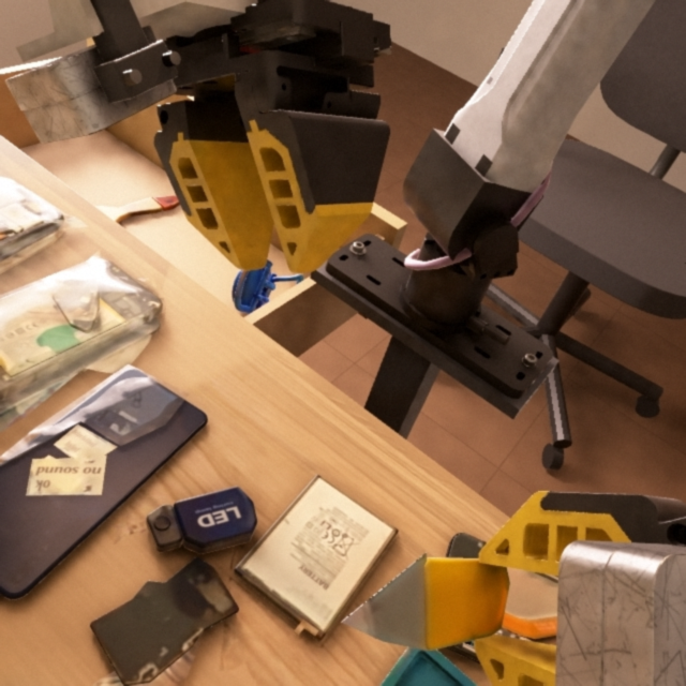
[request] depth from camera for the black cover @ (147,619)
Measure in mm.
[reply] 337
[request] How far does the camera sit from the spot at (659,623) in mm?
[reply] 120
[request] Distance between the spot at (638,49) and the blue phone back cover @ (46,522) please
Measure in mm.
[reply] 1502
[request] At what distance from the camera does the blue phone back cover @ (46,522) appear in mm?
[reply] 359
[request] Depth order question: does the white phone battery @ (292,558) come after the bagged phone @ (93,330) going away from the camera?
[reply] No
[request] Can you tell me whether the spot at (357,358) or the spot at (634,256) is closer to the camera?
[reply] spot at (634,256)
